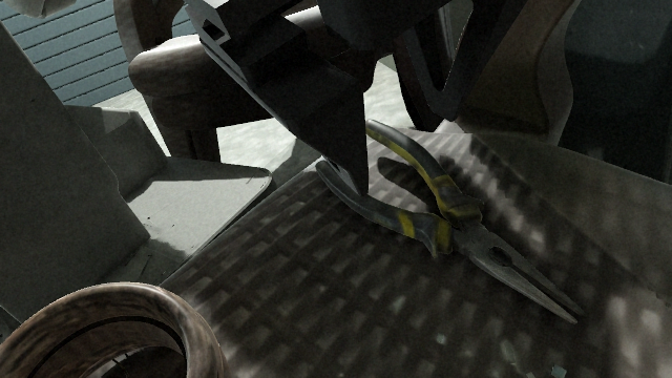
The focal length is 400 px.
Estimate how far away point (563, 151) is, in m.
0.266
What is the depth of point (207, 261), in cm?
27.8
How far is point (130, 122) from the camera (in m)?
0.669
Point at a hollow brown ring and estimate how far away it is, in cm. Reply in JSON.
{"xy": [68, 335], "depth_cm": 19.2}
